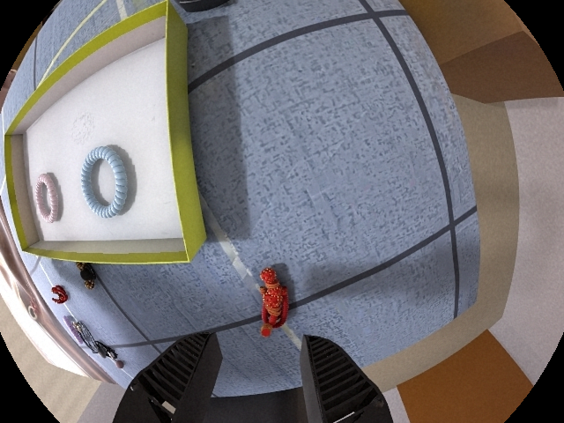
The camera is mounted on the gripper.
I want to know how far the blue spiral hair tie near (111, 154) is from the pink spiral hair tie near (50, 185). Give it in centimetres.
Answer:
11 cm
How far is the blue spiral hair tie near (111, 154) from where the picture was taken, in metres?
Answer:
0.11 m
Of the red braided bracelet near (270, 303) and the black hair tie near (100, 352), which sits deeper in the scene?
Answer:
the black hair tie
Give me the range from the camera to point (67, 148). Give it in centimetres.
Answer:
12 cm
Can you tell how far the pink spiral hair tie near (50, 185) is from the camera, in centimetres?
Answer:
12 cm
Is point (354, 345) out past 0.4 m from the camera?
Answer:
no
